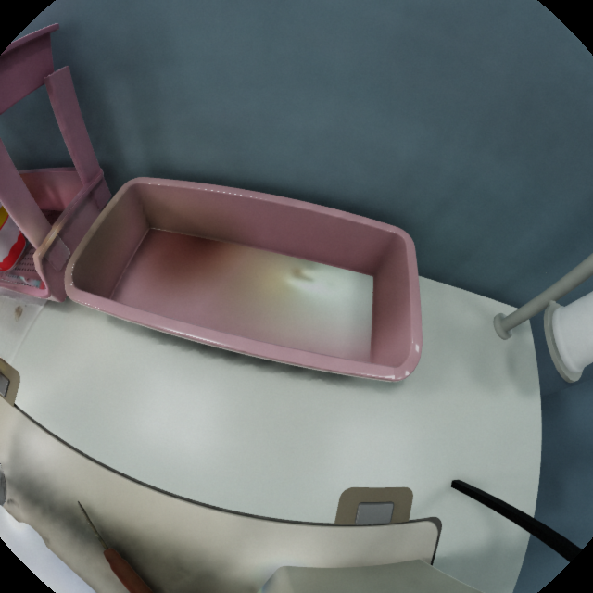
Between the point at (198, 567) and the point at (389, 523), the one more in the foreground is the point at (198, 567).
The vector from the point at (54, 285) to the pink tray at (279, 296) has a length of 20.3 centimetres.
The depth at the point at (107, 211) is 16.3 centimetres.
The point at (280, 312) lies at roughly 20.4 centimetres from the camera.
The distance from the camera to the point at (316, 309) is 21.0 centimetres.
